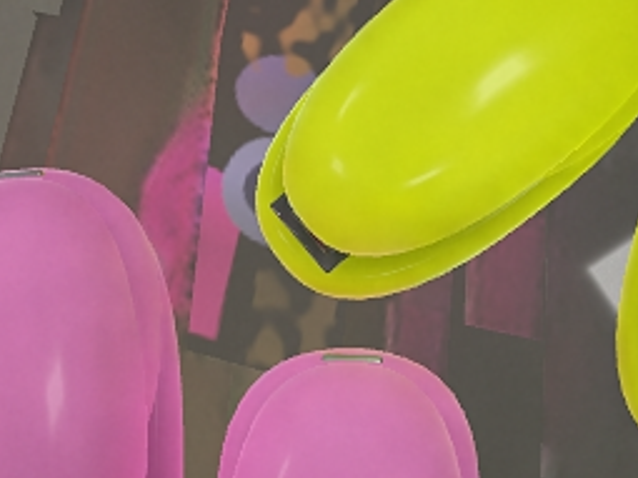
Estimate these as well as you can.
<question>Depth estimate for pixel (636, 103), please. I need it in mm.</question>
<answer>I'd estimate 128 millimeters.</answer>
<question>I'd like the distance from the camera to pixel (336, 98). I need it in mm.</question>
<answer>The depth is 119 millimeters.</answer>
<question>Find the distance between pixel (336, 98) and the yellow oval block at (509, 121). I need it in mm.</question>
<answer>It's about 19 millimeters.</answer>
<question>the depth at the yellow oval block at (509, 121)? I need it in mm.</question>
<answer>Around 117 millimeters.</answer>
<question>Is the gap between the camera and pixel (308, 371) smaller than 200 millimeters?</question>
<answer>yes</answer>
<question>Find the depth of pixel (326, 289). I need it in mm.</question>
<answer>I'd say 133 millimeters.</answer>
<question>is the camera less than 54 millimeters away from pixel (461, 36)</question>
<answer>no</answer>
